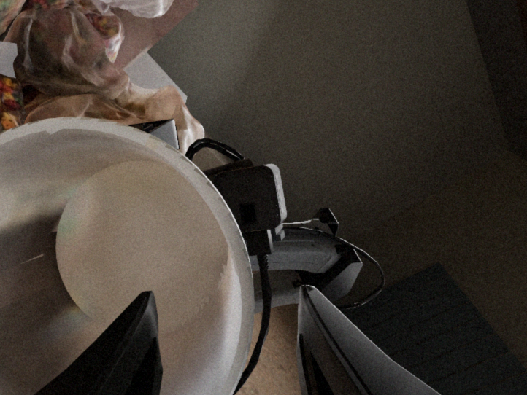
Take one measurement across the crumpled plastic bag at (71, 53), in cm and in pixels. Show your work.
True size ≈ 20.2 cm
Edge pixels: (13, 68), (105, 45)
Apparent size = √((105 - 13)² + (68 - 45)²) = 95 px
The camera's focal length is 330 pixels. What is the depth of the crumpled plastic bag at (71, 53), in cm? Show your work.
Depth = focal length × true size / apparent size = 330 × 20.2 / 95 = 70.2 cm
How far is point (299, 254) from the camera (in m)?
0.417
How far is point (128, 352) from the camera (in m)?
0.067
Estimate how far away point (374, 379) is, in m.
0.055
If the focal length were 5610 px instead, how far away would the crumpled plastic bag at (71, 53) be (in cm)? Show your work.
Depth = focal length × true size / apparent size = 5610 × 20.2 / 95 = 1192.9 cm
